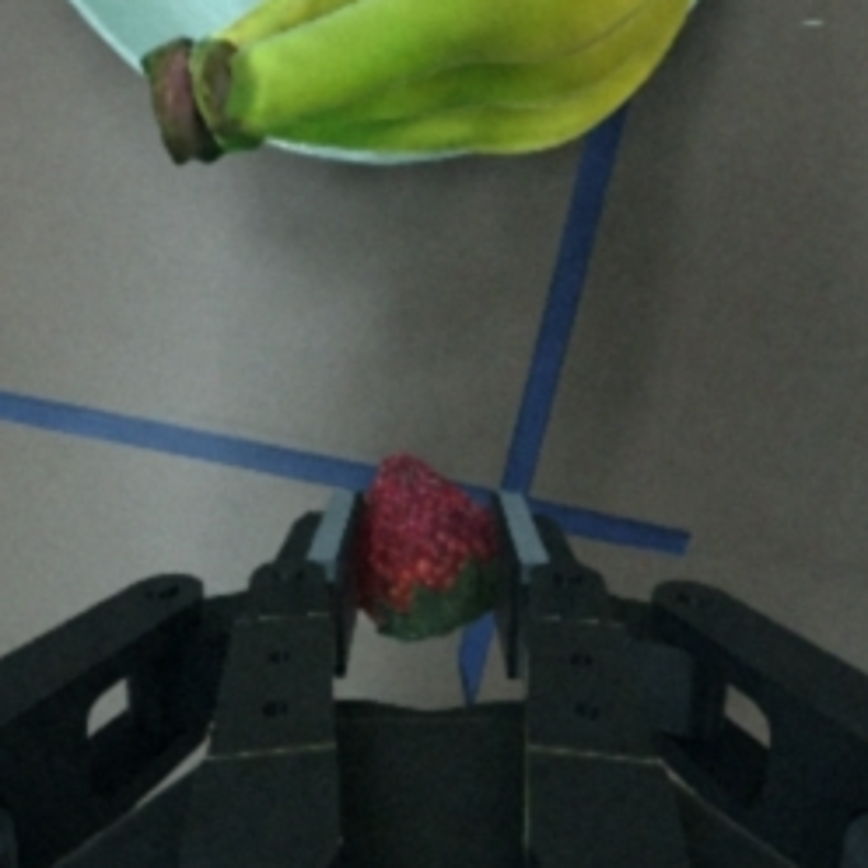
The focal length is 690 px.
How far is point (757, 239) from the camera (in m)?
0.212
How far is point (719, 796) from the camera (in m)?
0.094
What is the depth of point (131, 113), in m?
0.209
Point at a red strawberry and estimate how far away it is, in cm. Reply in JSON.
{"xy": [418, 523], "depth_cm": 13.4}
